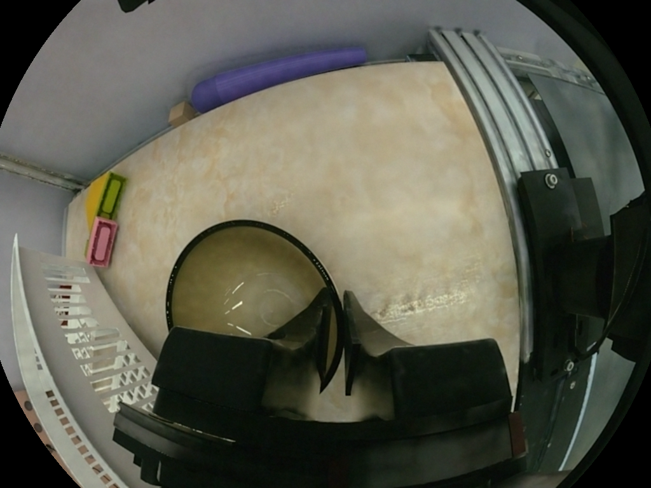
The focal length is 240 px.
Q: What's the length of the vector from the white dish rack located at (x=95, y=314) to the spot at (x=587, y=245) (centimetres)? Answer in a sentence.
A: The segment joining the white dish rack located at (x=95, y=314) and the spot at (x=587, y=245) has a length of 46.9cm.
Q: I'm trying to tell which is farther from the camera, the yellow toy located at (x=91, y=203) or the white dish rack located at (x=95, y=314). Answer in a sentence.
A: Of the pair the yellow toy located at (x=91, y=203) and the white dish rack located at (x=95, y=314), the one farther out is the yellow toy.
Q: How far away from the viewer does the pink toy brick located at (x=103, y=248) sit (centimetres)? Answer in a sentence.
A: The distance from the camera to the pink toy brick located at (x=103, y=248) is 22.3cm.
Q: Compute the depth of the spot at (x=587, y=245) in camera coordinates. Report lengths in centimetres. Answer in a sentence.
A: The spot at (x=587, y=245) has a depth from the camera of 9.9cm.
